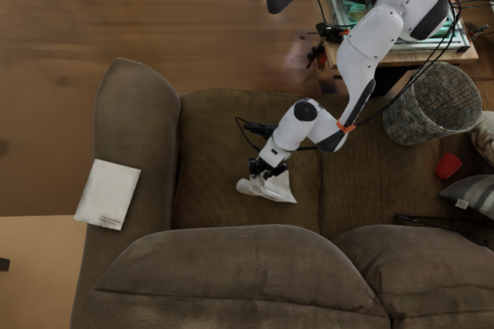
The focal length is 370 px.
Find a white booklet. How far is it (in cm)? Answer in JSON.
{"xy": [114, 197], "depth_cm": 101.0}
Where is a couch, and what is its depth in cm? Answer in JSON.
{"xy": [226, 281], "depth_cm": 83.2}
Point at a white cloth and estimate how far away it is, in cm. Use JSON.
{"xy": [267, 190], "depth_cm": 129.3}
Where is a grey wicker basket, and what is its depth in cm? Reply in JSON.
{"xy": [414, 115], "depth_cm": 131.0}
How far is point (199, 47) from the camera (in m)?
2.128
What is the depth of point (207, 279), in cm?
82.0
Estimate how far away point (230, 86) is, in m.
2.059
